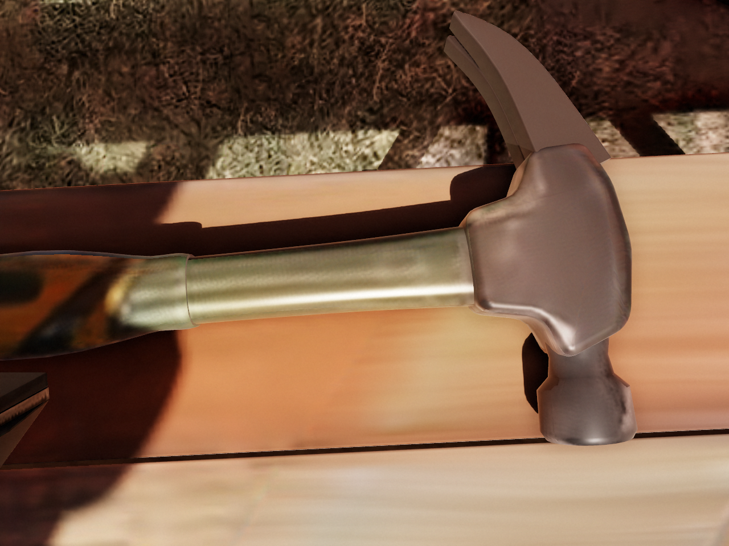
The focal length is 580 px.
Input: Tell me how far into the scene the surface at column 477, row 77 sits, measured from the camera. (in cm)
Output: 20 centimeters
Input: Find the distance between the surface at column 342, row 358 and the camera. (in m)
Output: 0.20 meters
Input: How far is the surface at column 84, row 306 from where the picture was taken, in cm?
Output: 18 centimeters
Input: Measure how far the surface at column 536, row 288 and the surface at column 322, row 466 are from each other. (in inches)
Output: 4 inches
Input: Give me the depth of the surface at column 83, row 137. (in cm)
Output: 91 centimeters
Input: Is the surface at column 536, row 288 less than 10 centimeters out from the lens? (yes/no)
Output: No
